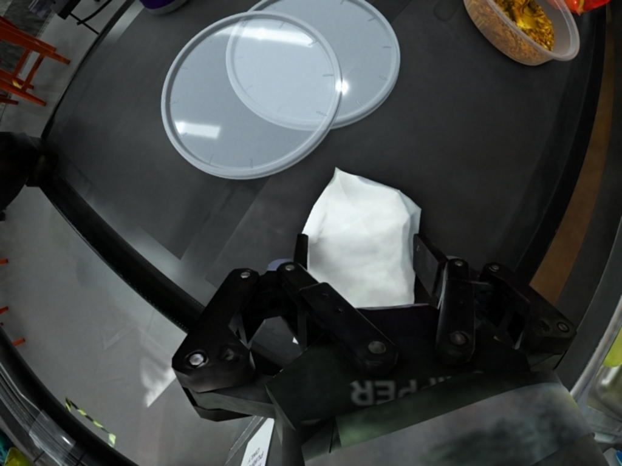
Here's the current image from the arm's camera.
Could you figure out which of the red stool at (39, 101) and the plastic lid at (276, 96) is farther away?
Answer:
red stool
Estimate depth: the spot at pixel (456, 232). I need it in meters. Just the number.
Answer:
0.172
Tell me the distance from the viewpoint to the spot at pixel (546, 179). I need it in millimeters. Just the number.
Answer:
167
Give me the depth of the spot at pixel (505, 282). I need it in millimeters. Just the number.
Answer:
100
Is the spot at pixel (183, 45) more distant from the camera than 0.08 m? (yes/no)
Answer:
yes
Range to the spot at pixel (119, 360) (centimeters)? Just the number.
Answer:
109.2
